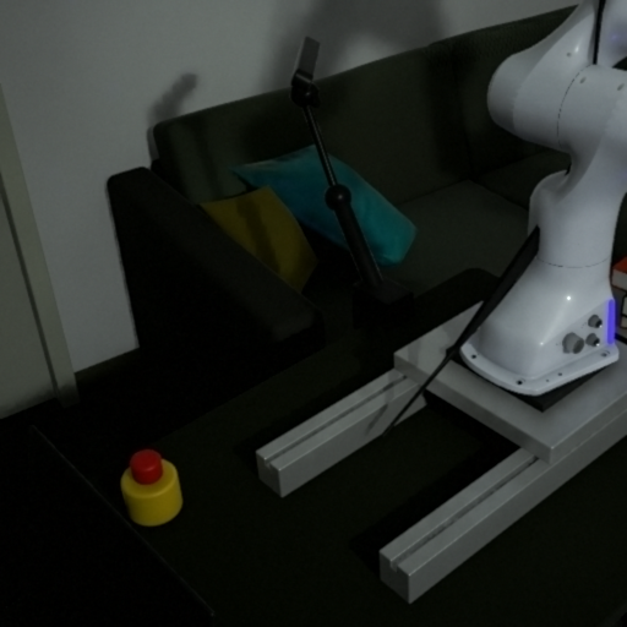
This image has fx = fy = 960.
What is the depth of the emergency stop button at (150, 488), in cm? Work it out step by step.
Real size ≈ 9.7 cm
Opposite edges: (143, 450), (158, 525)
Size in the image = √((158 − 143)² + (525 − 450)²) = 76 px
Distance = focal length × real size / size in the image = 960 × 9.7 / 76 = 122.5 cm
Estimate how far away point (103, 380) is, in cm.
259.7
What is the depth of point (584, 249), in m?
1.226
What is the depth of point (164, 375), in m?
2.469
